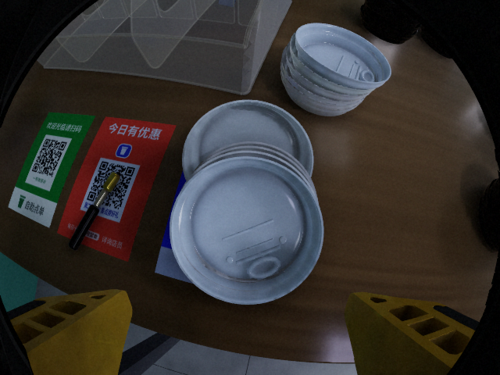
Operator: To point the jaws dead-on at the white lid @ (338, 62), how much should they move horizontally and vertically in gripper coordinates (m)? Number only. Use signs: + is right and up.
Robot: 0.083, 0.115
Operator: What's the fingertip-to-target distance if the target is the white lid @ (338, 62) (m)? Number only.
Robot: 0.197
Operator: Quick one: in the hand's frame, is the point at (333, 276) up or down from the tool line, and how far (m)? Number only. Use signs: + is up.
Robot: -0.039
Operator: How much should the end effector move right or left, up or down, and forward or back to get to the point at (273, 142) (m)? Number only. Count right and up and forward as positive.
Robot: 0.023, 0.050, 0.093
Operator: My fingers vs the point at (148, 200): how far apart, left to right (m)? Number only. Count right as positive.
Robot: -0.070
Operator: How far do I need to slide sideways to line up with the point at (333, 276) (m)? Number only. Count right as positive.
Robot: 0.067
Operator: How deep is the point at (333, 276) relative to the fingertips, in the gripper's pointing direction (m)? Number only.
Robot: 0.062
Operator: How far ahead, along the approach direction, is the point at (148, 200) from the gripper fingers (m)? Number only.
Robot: 0.099
